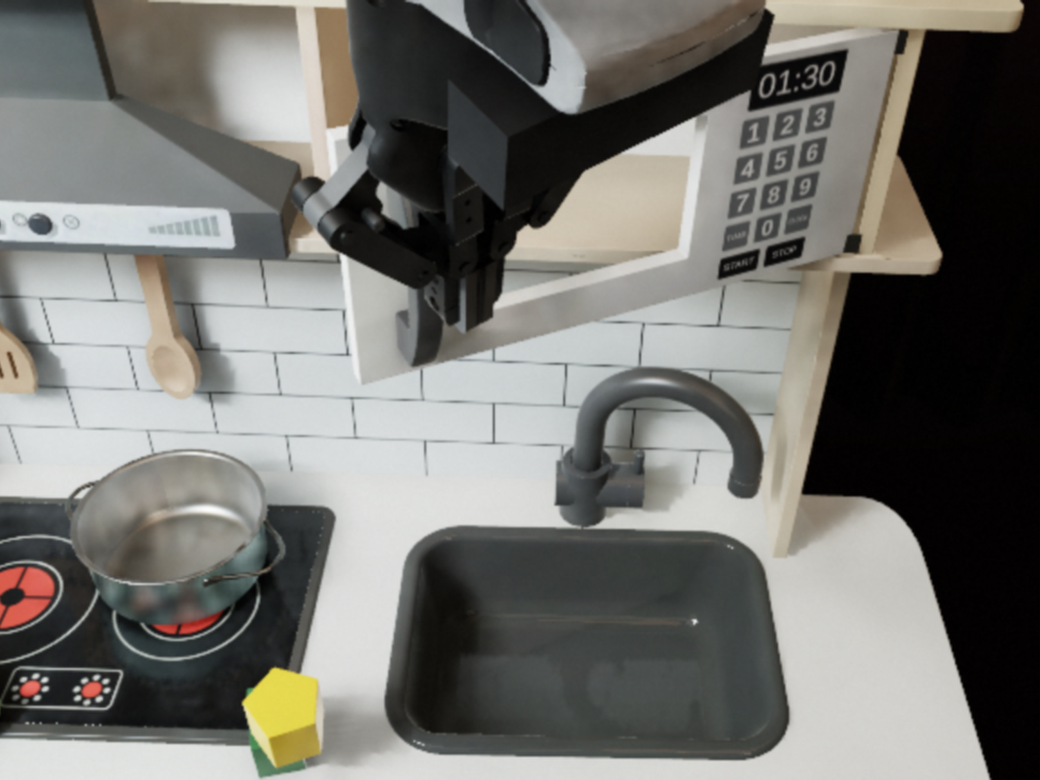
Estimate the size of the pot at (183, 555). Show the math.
Physical size ~ 11.5 cm
Opposite edges: (92, 577), (265, 491)
Apparent size = sqrt((265 - 92)**2 + (577 - 491)**2) = 193 px
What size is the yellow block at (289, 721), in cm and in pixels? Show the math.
Physical size ~ 5.3 cm
Opposite edges: (272, 670), (302, 760)
Apparent size = sqrt((302 - 272)**2 + (760 - 670)**2) = 95 px
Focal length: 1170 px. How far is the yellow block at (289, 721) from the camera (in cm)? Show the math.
Distance = focal length * physical size / apparent size = 1170 * 5.3 / 95 = 65.3 cm
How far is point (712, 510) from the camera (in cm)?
84.3
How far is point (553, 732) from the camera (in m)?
0.768
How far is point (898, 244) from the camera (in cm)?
63.3
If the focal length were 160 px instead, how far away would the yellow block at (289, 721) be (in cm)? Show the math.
Distance = focal length * physical size / apparent size = 160 * 5.3 / 95 = 8.9 cm
